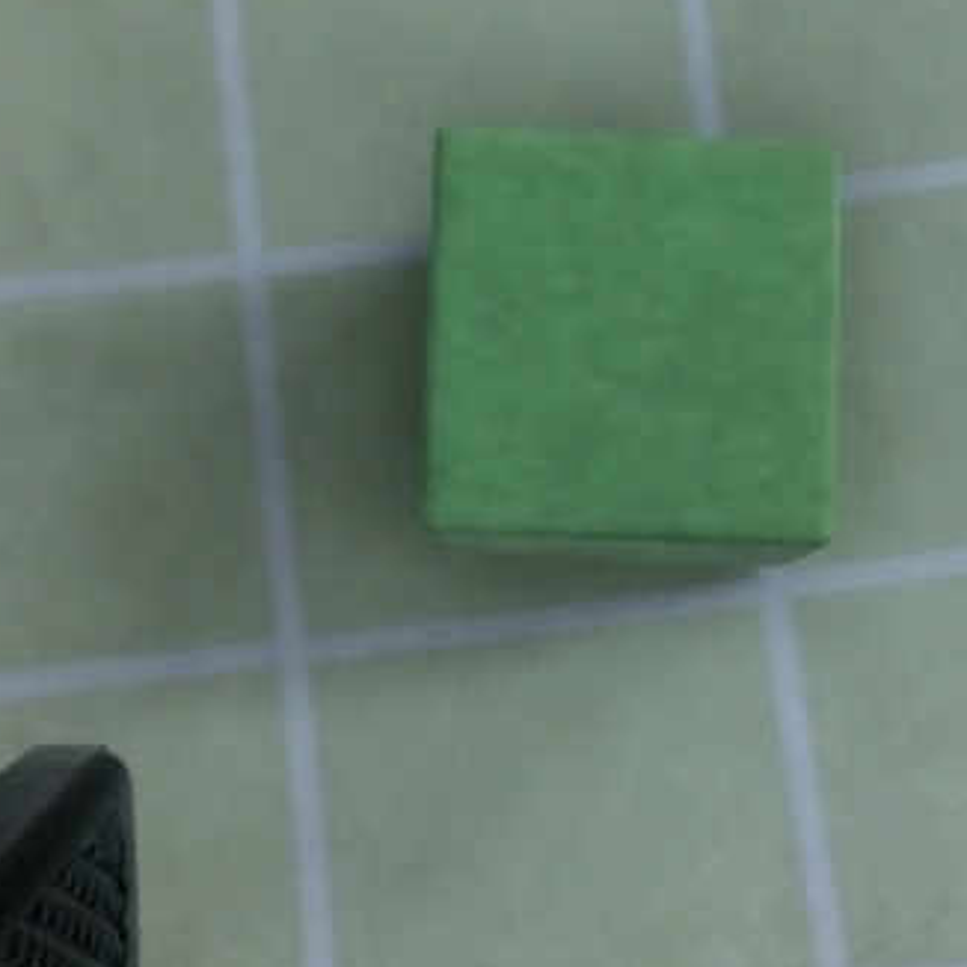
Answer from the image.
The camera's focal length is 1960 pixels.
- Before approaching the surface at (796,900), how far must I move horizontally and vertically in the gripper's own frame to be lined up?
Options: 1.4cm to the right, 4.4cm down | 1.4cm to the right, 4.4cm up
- 1.4cm to the right, 4.4cm down
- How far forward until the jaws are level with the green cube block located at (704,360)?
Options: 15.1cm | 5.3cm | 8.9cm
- 5.3cm
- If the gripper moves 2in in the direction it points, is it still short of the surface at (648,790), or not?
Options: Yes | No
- Yes
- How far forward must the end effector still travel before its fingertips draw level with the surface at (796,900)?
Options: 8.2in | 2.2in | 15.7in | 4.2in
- 2.2in
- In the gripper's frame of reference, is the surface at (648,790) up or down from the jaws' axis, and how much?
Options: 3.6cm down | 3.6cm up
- 3.6cm down
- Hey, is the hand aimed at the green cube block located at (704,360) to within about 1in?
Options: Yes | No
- Yes
